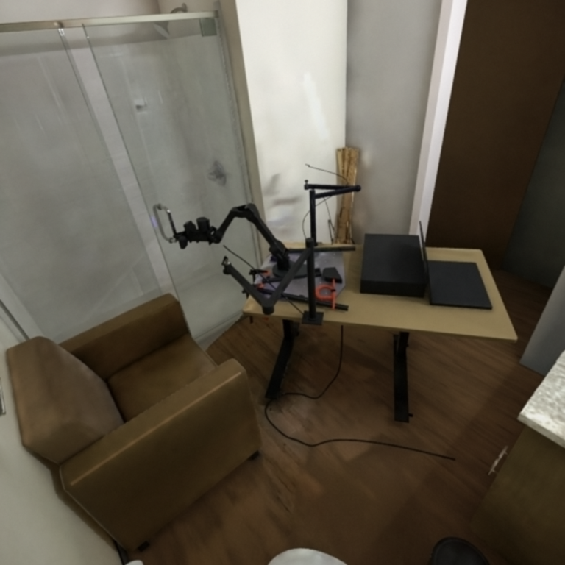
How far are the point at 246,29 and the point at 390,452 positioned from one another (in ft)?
7.611

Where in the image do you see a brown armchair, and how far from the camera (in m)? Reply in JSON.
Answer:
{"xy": [143, 368], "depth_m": 1.810}

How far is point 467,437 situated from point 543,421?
96.6 cm

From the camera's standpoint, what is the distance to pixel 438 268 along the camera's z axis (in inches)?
69.78

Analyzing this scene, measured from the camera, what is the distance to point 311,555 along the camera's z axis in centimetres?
111.9

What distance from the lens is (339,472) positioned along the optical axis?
5.753 ft

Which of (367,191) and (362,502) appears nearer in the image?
(362,502)

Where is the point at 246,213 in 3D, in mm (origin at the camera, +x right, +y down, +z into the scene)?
(-175, -338, 1676)

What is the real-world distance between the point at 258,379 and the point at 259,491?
69.3cm

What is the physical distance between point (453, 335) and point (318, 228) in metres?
1.501

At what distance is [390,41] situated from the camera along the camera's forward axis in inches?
77.16

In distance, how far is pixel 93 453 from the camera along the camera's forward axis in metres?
1.191

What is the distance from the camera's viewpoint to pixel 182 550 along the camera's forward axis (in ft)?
5.059

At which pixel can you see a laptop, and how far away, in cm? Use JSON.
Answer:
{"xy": [442, 288], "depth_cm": 164.4}

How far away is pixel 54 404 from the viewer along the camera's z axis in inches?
46.58

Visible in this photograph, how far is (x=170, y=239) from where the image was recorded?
191.7 cm

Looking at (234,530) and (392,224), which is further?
(392,224)

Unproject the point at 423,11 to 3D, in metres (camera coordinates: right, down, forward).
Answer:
(0.729, -1.404, 1.767)

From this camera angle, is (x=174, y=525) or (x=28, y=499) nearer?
(x=28, y=499)
